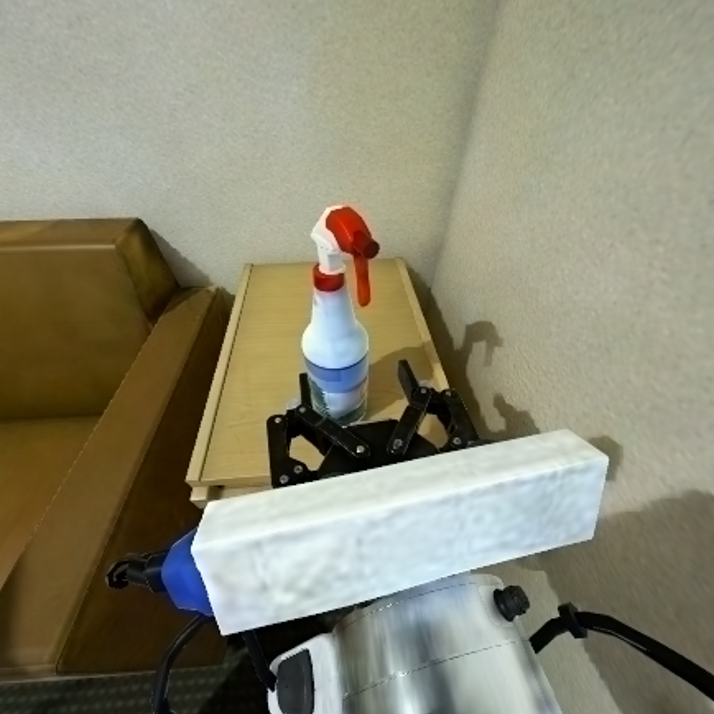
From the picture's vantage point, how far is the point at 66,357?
69.3 cm

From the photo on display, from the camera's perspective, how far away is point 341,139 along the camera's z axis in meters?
0.60

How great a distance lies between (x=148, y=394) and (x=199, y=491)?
0.780ft

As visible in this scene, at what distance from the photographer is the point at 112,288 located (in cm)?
63.8

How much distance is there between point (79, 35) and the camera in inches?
18.84

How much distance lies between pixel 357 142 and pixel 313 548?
2.291 ft

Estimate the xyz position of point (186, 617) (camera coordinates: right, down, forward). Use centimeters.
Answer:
(-31.7, 48.3, 57.7)

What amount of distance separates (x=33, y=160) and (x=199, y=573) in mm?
861

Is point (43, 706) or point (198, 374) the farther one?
point (43, 706)

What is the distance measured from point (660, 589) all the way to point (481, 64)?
752 mm

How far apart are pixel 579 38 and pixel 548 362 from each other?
0.35 meters

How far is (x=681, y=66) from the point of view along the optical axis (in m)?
0.24

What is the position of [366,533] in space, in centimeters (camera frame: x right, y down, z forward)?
(0.2, 5.4, 9.4)

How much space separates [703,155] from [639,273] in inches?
3.45

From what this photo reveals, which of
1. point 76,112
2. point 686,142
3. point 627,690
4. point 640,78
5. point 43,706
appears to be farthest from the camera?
point 43,706

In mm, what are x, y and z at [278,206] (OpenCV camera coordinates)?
(-172, -326, 683)

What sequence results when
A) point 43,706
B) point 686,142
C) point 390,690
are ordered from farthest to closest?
point 43,706, point 686,142, point 390,690

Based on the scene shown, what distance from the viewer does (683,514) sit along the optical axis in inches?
9.61

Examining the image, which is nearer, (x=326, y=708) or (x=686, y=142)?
(x=326, y=708)

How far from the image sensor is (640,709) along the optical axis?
284 mm

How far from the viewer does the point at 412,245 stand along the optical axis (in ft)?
2.55

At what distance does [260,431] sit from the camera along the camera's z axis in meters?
0.47

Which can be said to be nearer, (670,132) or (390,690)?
(390,690)
